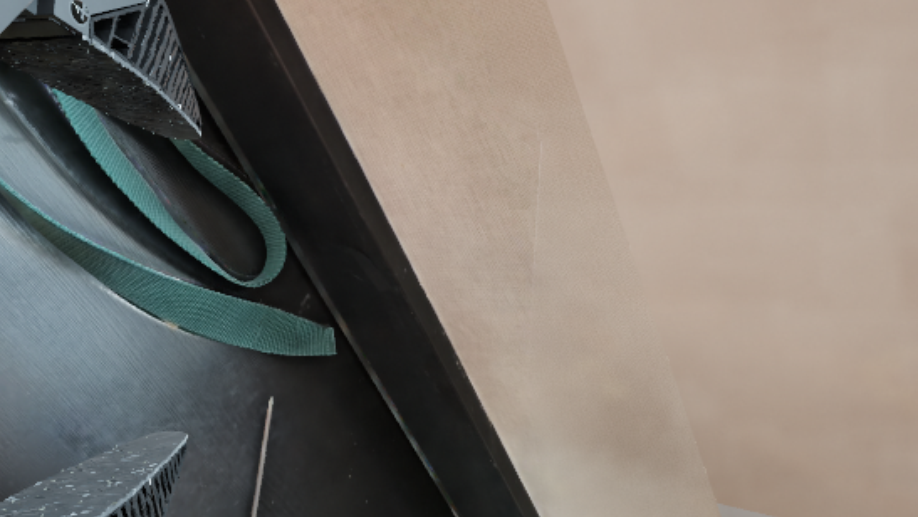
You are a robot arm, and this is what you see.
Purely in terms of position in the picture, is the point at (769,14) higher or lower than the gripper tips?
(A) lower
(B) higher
B
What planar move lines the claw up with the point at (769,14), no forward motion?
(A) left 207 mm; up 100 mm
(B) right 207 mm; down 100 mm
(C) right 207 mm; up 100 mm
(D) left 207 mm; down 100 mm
C
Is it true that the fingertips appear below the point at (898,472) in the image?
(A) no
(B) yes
A
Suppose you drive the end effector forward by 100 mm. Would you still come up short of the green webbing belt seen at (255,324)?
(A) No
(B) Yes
B
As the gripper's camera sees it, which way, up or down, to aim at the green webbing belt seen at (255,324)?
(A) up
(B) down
B
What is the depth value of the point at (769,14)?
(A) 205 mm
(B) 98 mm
A
